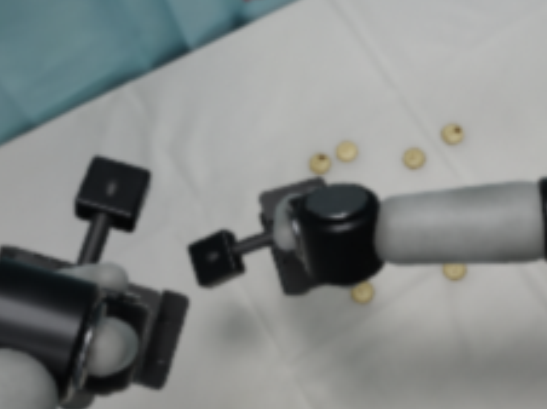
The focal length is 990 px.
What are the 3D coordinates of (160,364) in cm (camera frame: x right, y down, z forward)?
(-7.7, 11.0, 68.8)

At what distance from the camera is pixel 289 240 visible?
31.62 inches

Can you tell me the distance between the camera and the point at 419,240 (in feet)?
2.369

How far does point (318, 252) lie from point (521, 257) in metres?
0.149

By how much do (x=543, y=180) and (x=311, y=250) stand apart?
179 mm

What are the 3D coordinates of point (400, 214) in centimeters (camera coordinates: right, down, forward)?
(9.4, 0.7, 72.7)

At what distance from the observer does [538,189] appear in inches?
28.17

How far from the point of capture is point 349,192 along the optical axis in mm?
747

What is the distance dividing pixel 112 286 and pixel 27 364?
0.097 metres

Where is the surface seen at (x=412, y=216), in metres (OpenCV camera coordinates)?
(0.102, 0.009, 0.724)

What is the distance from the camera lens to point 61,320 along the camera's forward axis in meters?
0.490

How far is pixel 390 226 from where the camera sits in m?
0.726

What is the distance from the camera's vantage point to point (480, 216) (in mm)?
712

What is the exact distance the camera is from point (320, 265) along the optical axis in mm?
742

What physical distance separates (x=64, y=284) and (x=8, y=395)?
66 millimetres

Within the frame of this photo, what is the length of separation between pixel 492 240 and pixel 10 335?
36.6cm

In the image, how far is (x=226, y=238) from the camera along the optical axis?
0.896m
